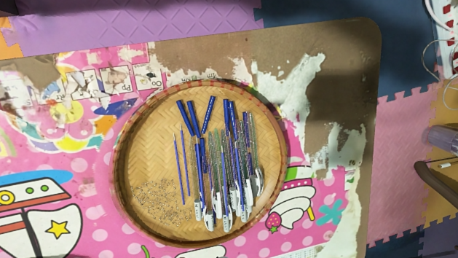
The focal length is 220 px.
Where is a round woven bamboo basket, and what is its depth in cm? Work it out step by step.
Location: (155, 160)
Opposite edges: (133, 229), (261, 101)
Size in pixels = √((261 − 133)² + (229 − 101)²) = 181 px
Actual size ≈ 26.8 cm
Depth = focal length × actual size ÷ size in pixels = 220 × 26.8 ÷ 181 = 32.6 cm
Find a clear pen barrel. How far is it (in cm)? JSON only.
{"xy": [217, 190], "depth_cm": 33.2}
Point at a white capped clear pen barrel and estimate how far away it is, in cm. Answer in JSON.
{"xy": [244, 173], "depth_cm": 32.4}
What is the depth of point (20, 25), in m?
0.499
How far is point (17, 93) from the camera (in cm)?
27.3
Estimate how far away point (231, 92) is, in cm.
31.1
